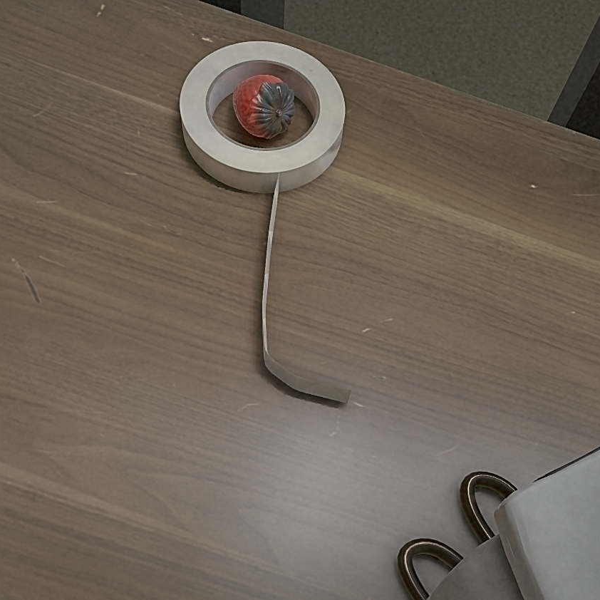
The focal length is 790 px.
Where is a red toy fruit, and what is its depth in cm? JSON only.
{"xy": [258, 116], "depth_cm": 54.8}
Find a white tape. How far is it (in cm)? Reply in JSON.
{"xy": [215, 81], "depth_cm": 56.3}
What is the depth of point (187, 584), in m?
0.454
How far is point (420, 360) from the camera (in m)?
0.524
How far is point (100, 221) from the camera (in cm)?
53.9
